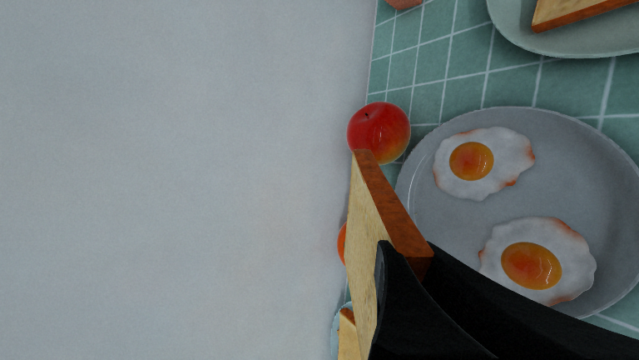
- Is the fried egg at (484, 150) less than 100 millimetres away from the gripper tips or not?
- Nope
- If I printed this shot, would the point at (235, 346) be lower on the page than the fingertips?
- Yep
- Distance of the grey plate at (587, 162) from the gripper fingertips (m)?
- Approx. 0.176 metres
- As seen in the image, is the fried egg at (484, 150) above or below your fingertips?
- Above
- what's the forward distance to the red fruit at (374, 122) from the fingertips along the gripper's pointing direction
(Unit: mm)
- Approx. 162 millimetres
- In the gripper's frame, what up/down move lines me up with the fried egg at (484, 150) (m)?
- 0.029 metres up
